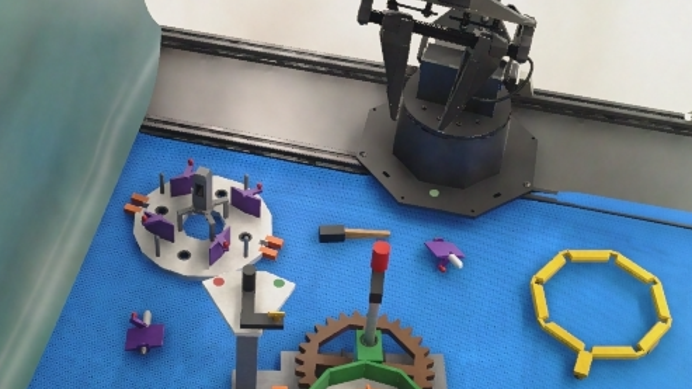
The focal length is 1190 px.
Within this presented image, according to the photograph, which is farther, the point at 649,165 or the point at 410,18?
the point at 649,165

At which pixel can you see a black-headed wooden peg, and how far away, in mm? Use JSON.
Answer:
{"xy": [326, 235], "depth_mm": 1299}

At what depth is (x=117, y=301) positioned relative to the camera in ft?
4.034

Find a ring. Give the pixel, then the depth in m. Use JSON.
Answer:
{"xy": [654, 332], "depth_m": 1.231}

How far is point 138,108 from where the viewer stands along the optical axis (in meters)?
1.402

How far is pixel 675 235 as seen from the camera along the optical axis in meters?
1.344

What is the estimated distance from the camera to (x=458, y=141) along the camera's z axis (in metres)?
1.304

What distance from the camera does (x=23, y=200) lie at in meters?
1.188

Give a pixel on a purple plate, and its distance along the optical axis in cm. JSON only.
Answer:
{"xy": [141, 333], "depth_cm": 119.3}

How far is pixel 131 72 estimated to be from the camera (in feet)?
4.681

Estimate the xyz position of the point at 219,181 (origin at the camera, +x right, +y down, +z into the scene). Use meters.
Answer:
(-0.143, -0.014, 1.351)

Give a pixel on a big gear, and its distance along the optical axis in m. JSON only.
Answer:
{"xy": [322, 363], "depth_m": 1.162}

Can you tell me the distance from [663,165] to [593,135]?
9.1 centimetres

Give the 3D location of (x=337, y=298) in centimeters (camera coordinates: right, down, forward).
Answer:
(-0.9, 11.0, 125.5)

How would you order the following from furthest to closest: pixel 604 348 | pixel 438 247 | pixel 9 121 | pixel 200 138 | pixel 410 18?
pixel 200 138
pixel 438 247
pixel 604 348
pixel 9 121
pixel 410 18

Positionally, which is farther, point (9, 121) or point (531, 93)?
point (531, 93)

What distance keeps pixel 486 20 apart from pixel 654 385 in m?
0.422

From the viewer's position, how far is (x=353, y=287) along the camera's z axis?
4.159 ft

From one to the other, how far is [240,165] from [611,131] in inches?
18.20

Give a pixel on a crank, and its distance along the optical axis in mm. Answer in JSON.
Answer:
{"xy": [379, 256], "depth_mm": 1083}

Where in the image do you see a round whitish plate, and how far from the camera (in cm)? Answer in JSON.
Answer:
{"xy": [249, 222], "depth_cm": 131.0}

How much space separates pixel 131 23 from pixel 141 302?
391 mm

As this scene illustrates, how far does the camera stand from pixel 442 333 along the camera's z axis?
123.3 cm
